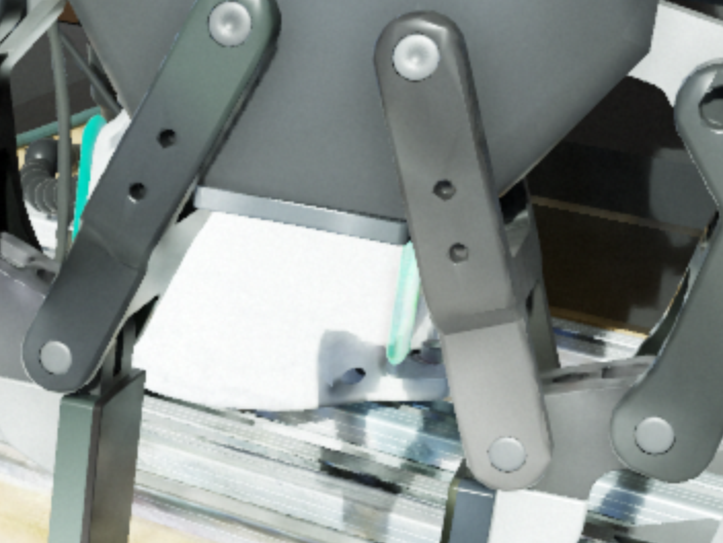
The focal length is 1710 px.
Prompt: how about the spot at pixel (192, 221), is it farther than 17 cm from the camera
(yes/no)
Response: yes

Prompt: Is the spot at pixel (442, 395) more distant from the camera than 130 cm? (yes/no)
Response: no

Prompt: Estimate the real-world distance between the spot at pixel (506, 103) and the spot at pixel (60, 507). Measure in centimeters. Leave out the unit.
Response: 9.1

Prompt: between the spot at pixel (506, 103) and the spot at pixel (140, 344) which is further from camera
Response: spot at pixel (140, 344)

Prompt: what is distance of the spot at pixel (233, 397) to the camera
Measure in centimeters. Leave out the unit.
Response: 68.1

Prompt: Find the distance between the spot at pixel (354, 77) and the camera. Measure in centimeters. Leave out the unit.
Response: 23.4

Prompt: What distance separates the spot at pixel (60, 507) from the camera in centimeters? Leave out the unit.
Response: 25.8

